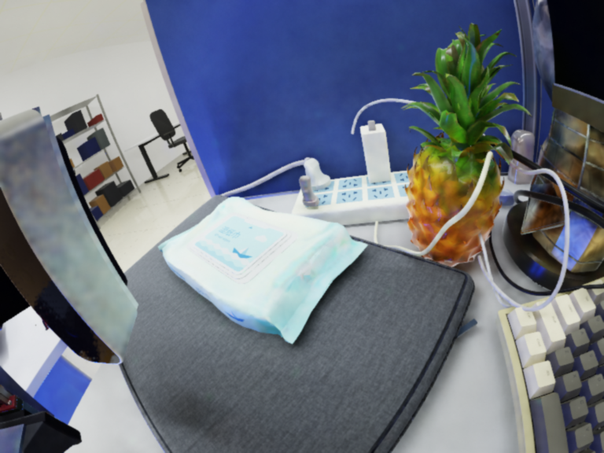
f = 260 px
(1) Depth-wise, which is further back, the white plug at (310,170) or pixel (402,432)?
Solution: The white plug at (310,170)
(2) For the white power adapter at (375,142) and the pineapple at (430,204), whose distance to the camera is larger?
Solution: The white power adapter
(3) Is pixel (304,112) further away from the camera than pixel (574,281)?
Solution: Yes
